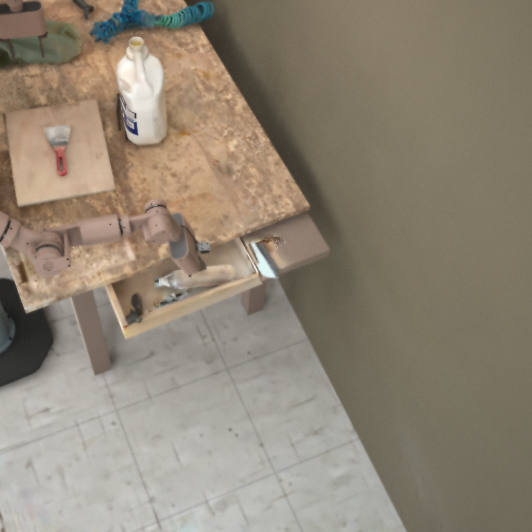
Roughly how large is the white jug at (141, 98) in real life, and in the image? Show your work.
Physical size ≈ 32.1 cm
Edge pixels: (137, 36), (144, 144)
Size in the image = √((144 − 137)² + (144 − 36)²) = 108 px
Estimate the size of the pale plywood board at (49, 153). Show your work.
Physical size ≈ 29.2 cm
Edge pixels: (10, 160), (105, 143)
Size in the image = √((105 − 10)² + (160 − 143)²) = 97 px
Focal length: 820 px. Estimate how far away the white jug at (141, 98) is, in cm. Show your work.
Depth = focal length × physical size ÷ size in the image = 820 × 32.1 ÷ 108 = 243.7 cm
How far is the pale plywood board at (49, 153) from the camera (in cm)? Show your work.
Depth = focal length × physical size ÷ size in the image = 820 × 29.2 ÷ 97 = 246.8 cm
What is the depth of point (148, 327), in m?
2.316
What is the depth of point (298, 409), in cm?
306.9
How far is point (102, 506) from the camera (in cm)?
283.7
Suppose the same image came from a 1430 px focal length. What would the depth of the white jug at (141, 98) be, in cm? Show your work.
Depth = focal length × physical size ÷ size in the image = 1430 × 32.1 ÷ 108 = 425.0 cm
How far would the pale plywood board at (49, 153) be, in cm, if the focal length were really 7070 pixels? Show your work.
Depth = focal length × physical size ÷ size in the image = 7070 × 29.2 ÷ 97 = 2128.3 cm
